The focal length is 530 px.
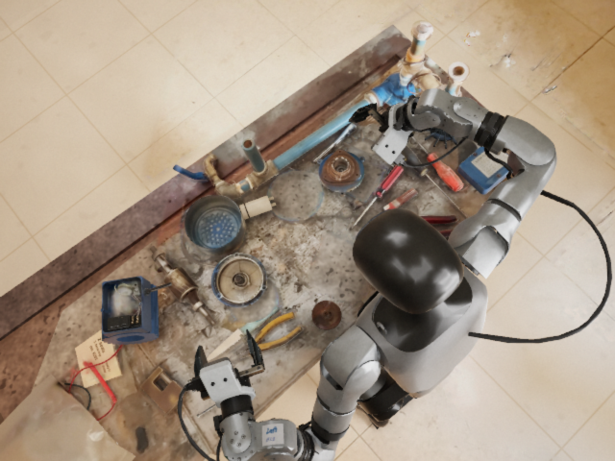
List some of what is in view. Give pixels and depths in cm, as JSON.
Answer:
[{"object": "open metal cylinder", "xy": [221, 233], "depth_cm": 115.4}, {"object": "yellow handled pliers", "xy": [267, 347], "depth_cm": 104.1}, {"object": "rusty blue housing", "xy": [356, 174], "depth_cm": 114.4}, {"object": "blue motor stator housing", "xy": [120, 303], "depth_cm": 101.3}]

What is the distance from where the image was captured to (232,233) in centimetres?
115.2

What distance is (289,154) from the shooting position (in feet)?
3.82

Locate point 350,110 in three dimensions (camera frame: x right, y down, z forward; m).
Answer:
(0.097, -0.271, 1.197)

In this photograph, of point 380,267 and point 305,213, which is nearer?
point 380,267

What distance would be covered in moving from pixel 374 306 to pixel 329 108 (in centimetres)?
58.9

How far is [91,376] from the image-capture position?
1.06m

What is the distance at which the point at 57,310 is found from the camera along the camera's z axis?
1.13 meters

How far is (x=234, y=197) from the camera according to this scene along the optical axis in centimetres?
114.8

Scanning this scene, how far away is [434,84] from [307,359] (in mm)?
625

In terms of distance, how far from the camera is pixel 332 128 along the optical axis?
1.19 metres

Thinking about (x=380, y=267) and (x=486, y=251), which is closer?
(x=380, y=267)

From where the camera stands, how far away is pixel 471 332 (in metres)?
0.85

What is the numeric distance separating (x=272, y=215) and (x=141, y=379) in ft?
1.41

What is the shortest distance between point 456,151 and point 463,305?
1.615ft

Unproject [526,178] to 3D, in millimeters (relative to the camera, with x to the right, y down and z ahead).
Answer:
(360, -86, 871)

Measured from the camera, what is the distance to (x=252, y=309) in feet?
3.57

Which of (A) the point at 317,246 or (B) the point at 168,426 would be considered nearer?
(B) the point at 168,426
